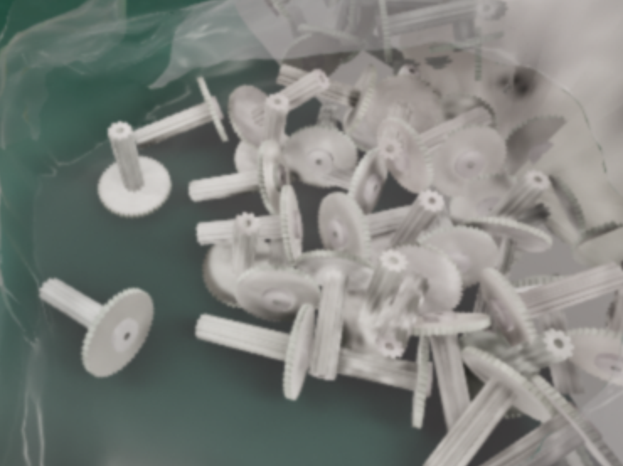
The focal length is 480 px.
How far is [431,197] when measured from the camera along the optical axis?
0.116 metres

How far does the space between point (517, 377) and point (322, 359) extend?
0.127ft

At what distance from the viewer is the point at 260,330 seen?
0.115 m

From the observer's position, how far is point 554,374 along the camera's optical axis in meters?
0.129

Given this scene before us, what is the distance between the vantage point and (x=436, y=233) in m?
0.121

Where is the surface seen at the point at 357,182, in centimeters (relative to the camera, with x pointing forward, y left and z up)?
(12.6, -1.1, 1.3)

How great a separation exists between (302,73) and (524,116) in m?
0.063

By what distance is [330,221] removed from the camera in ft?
0.415

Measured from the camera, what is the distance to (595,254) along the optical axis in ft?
0.442

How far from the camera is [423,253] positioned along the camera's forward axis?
0.396 ft

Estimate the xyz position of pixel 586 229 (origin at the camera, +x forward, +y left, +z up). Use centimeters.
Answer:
(13.4, -6.8, 0.2)

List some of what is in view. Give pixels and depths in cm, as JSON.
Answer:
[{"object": "white gear", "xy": [108, 338], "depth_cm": 10.5}]

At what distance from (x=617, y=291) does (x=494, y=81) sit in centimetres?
6.4

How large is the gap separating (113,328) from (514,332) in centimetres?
8.9

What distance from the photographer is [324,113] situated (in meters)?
0.147
